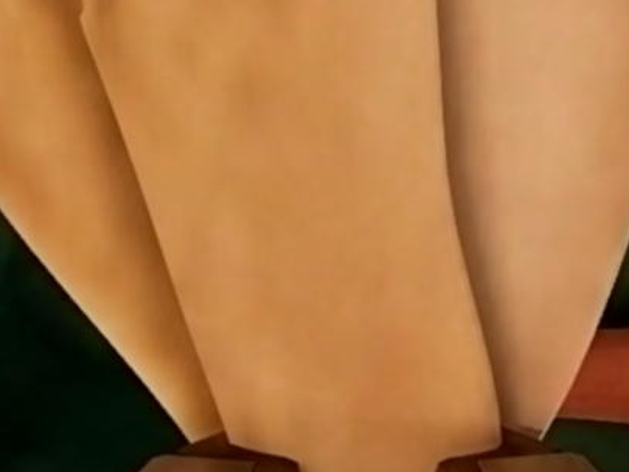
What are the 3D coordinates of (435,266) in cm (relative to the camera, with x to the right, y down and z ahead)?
(1.1, 0.3, 10.7)

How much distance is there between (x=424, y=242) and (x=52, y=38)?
0.140 ft

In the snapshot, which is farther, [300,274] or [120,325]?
[120,325]

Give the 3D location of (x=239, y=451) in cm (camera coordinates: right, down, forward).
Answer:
(-0.7, 2.2, 11.9)

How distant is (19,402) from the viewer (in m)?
0.212

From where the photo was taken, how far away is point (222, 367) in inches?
4.48

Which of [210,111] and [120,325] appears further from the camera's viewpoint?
[120,325]

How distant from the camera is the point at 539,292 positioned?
0.117 m

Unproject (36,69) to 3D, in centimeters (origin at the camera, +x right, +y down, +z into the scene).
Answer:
(-2.8, -1.7, 12.0)

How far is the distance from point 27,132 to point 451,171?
0.044 m

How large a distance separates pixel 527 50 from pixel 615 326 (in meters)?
0.134

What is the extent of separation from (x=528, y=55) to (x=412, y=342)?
0.094 feet

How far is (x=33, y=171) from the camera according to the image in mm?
124

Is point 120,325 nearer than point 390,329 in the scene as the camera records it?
No

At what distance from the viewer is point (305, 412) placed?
113 mm

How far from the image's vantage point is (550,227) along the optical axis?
114 mm

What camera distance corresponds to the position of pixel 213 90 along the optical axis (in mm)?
101

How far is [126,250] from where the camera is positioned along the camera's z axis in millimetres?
126

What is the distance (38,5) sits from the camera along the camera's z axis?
0.116 meters

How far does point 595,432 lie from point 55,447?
10.8 centimetres
